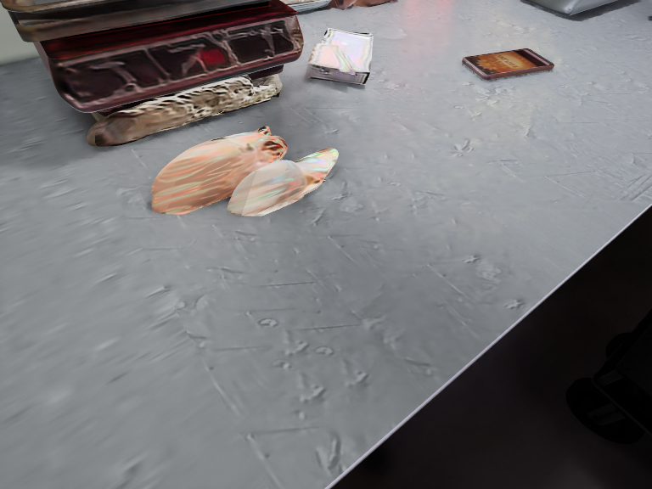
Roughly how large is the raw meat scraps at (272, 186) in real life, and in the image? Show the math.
Actual size ≈ 14.8 cm
Opposite edges: (227, 206), (336, 159)
Size in the image = √((336 - 227)² + (206 - 159)²) = 119 px
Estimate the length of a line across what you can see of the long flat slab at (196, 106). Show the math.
Actual size ≈ 28.2 cm
Opposite edges: (88, 133), (281, 85)
Size in the image = √((281 - 88)² + (133 - 85)²) = 199 px
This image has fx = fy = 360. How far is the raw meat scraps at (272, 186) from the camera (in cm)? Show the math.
Distance from the camera = focal length · actual size / size in the image = 360 · 14.8 / 119 = 44.8 cm
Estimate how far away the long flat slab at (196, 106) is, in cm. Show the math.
Distance from the camera = focal length · actual size / size in the image = 360 · 28.2 / 199 = 51.0 cm
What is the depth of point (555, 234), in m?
0.425
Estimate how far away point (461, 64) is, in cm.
69.4
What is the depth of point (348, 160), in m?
0.489
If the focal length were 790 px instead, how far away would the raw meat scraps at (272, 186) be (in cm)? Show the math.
Distance from the camera = focal length · actual size / size in the image = 790 · 14.8 / 119 = 98.3 cm
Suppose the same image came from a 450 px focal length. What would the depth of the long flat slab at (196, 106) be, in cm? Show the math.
Distance from the camera = focal length · actual size / size in the image = 450 · 28.2 / 199 = 63.8 cm
